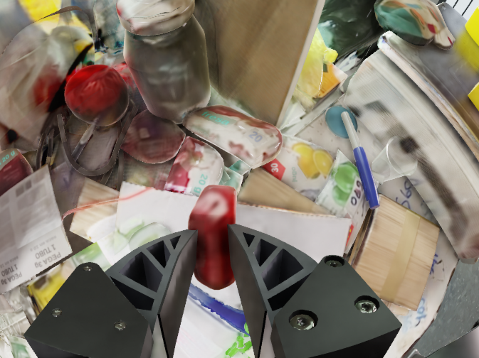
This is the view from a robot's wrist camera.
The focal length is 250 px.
(1) How should I move — left/right, up/down — so the gripper aims at the candy packet at [248, 131]? Tell me briefly.
Solution: Shift it 3.5 centimeters to the right and 4.3 centimeters up.
(2) In this picture, the printed card at [28, 206] is left of the gripper or right? Tell me briefly.
Solution: Confirmed: left.
(3) how far do the fingers have to go forward to get to the candy packet at [248, 131]
Tell me briefly.
Solution: That'd be 10.9 centimeters.
